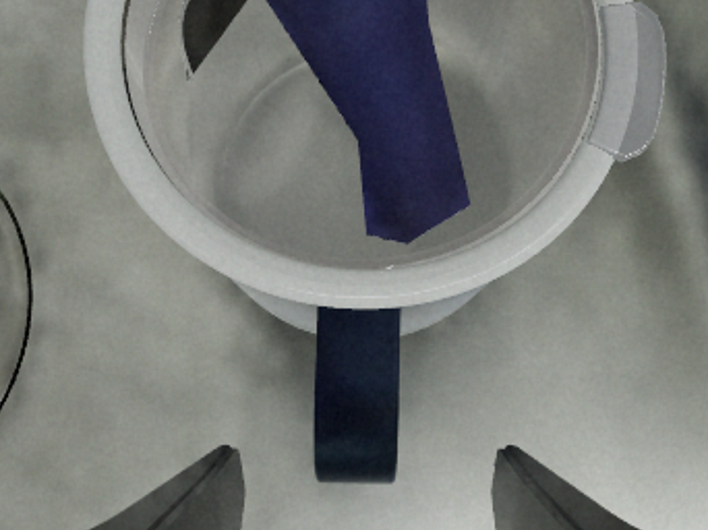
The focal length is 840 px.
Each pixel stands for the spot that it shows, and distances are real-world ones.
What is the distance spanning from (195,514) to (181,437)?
0.454 feet

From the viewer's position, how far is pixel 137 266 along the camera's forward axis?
0.776 feet

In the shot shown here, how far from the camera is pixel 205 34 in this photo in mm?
145

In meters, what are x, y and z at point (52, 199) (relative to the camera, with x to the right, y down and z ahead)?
(-0.086, -0.019, 0.240)

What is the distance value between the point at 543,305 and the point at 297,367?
7.1 cm

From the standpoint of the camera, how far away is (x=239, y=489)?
12.2 centimetres

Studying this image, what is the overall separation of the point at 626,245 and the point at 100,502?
0.159m

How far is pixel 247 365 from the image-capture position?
0.232 m

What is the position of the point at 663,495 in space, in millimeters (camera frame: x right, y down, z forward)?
(83, 61, 225)

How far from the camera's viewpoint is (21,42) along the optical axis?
247 mm

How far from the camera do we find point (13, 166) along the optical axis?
241mm

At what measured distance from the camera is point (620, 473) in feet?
0.742

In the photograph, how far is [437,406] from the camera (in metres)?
0.230

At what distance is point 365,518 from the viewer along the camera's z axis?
225 mm

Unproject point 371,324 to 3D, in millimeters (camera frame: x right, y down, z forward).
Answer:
(3, 10, 139)
